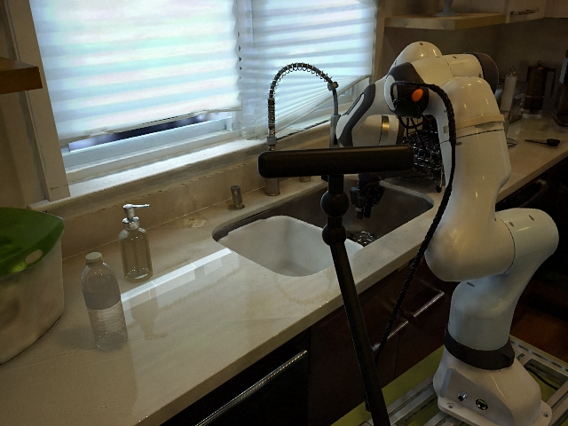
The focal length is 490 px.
**please estimate depth for the metal tap at (x=272, y=138)
A: 0.91 metres
B: 1.61 metres**
B

**please estimate depth for the clear water bottle at (x=105, y=334)
A: 0.66 metres
B: 0.96 metres**
B

**please estimate depth for the point at (x=163, y=183)
A: 0.50 metres
B: 0.29 metres
C: 1.46 metres
D: 0.85 metres**
C

**please estimate depth for the soap dispenser bottle at (x=131, y=243)
A: 0.26 metres
B: 0.55 metres
C: 2.43 metres
D: 1.15 metres**
D

**please estimate depth for the tap spout at (x=335, y=122)
A: 1.50 metres
B: 4.91 metres
C: 2.72 metres
D: 0.83 metres**
A

**please estimate depth for the coffee press at (x=535, y=107)
A: 1.47 metres
B: 4.79 metres
C: 2.65 metres
D: 0.81 metres**
C

**Depth check: is the point at (x=432, y=31) in front of the point at (x=110, y=206) from the camera's point of view?
A: Yes
B: No**
B

